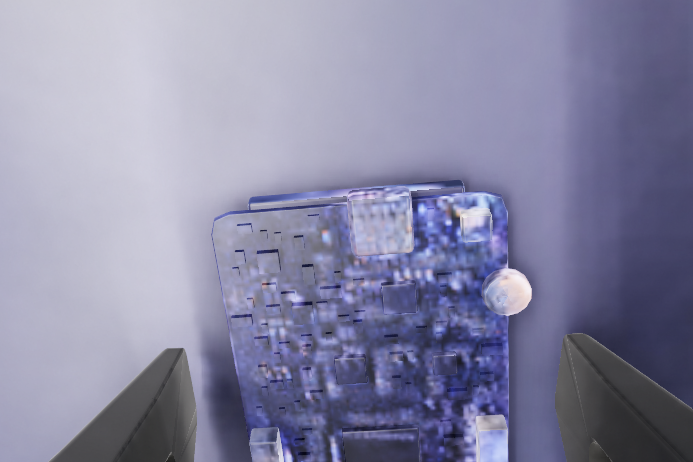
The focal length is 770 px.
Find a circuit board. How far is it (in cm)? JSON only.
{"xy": [331, 310], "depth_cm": 11.2}
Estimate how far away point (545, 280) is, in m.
0.114
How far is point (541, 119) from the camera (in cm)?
10.4
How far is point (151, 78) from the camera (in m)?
0.104
